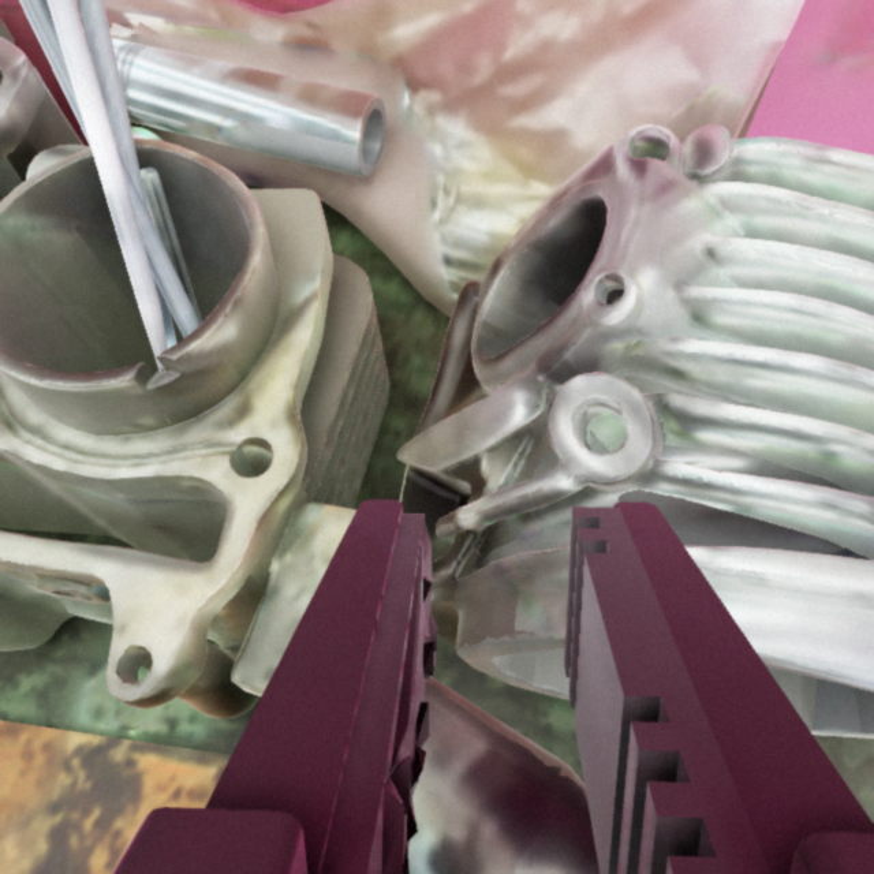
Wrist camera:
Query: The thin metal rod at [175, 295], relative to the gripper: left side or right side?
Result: Easy: left.
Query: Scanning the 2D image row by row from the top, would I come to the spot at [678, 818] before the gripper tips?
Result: No.
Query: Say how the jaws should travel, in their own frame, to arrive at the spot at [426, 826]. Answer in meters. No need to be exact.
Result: Go 0.01 m to the left, 0.04 m down and 0.01 m forward.
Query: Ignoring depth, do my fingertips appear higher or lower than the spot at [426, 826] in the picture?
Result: In the picture, the fingertips appear higher than the spot at [426, 826].
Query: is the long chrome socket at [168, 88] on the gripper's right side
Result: no
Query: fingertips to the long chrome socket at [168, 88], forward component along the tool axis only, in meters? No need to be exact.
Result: That'd be 0.18 m.
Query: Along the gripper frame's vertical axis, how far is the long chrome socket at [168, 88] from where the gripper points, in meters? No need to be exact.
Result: It's 0.06 m up in the gripper's frame.
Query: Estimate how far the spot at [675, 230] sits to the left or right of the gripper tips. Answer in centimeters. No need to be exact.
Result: 3 cm to the right, roughly.
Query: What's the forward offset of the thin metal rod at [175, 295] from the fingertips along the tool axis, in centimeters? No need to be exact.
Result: Something like 12 cm.
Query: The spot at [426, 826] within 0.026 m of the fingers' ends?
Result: no
